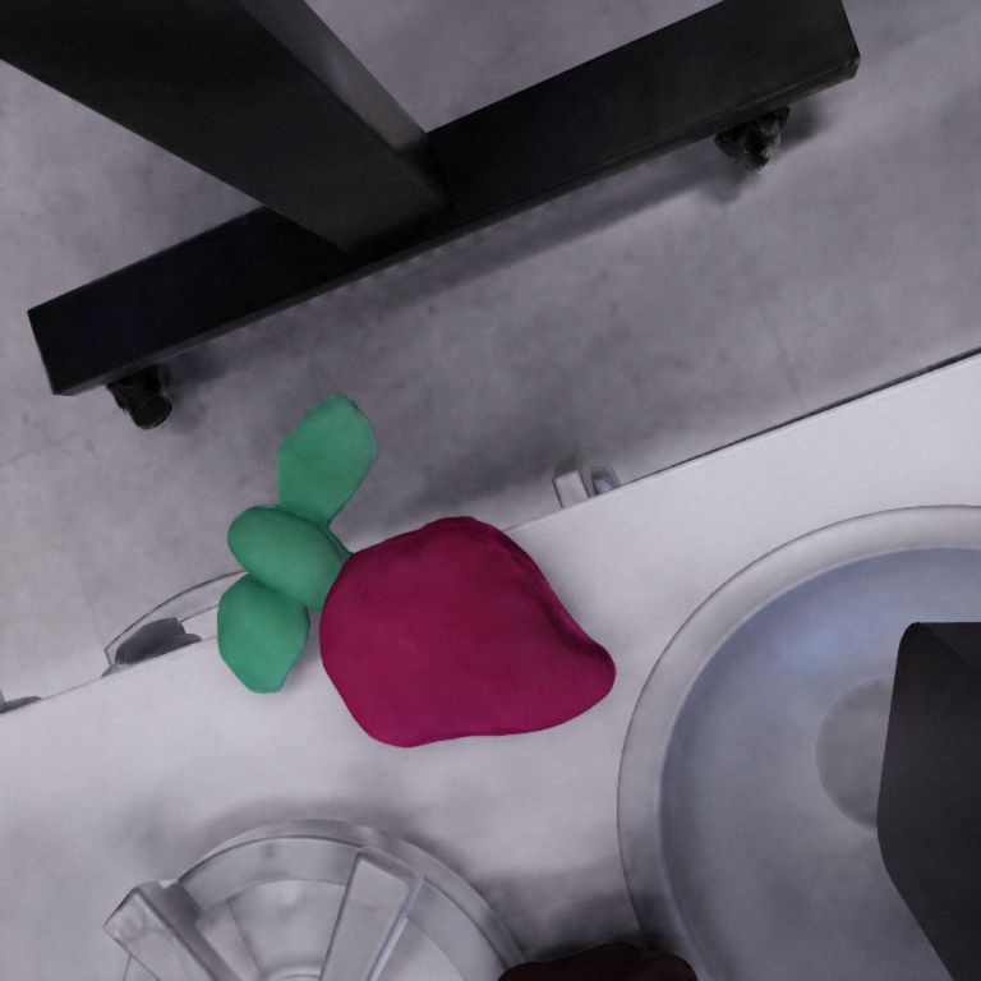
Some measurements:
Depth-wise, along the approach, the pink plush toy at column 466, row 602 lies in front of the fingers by 13 cm.
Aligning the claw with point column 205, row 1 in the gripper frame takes 10 cm to the left and 12 cm up.
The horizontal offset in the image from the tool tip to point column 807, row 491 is 9 cm to the right.
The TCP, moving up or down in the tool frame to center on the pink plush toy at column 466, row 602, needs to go 5 cm down.
